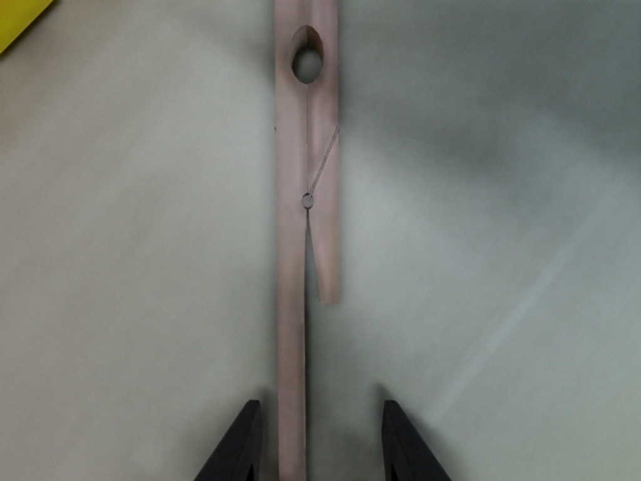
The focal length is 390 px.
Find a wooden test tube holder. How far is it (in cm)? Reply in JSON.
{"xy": [305, 128], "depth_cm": 11.0}
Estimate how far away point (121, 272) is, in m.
0.122
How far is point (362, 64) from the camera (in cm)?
12.2
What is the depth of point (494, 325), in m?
0.123
